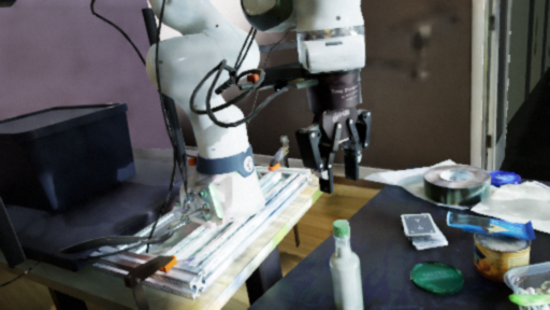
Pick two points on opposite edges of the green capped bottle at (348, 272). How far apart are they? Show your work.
Actual size: about 4.6 cm
Edge pixels: (331, 274), (360, 271)
Size in pixels = sqrt((360 - 331)^2 + (274 - 271)^2) = 29 px
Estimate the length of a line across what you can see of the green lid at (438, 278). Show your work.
Actual size: about 8.7 cm
Edge pixels: (410, 278), (462, 278)
Size in pixels = 462 - 410 = 52 px
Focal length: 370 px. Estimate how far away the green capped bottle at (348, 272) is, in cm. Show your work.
Distance from the camera = focal length * actual size / size in pixels = 370 * 4.6 / 29 = 58.7 cm
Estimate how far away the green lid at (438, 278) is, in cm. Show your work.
Distance from the camera = focal length * actual size / size in pixels = 370 * 8.7 / 52 = 61.9 cm
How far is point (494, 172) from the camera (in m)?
1.02
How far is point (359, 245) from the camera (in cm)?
80.0
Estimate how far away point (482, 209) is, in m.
0.85
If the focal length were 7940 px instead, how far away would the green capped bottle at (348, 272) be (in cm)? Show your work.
Distance from the camera = focal length * actual size / size in pixels = 7940 * 4.6 / 29 = 1259.4 cm
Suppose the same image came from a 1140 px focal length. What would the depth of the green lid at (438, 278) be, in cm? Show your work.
Distance from the camera = focal length * actual size / size in pixels = 1140 * 8.7 / 52 = 190.7 cm
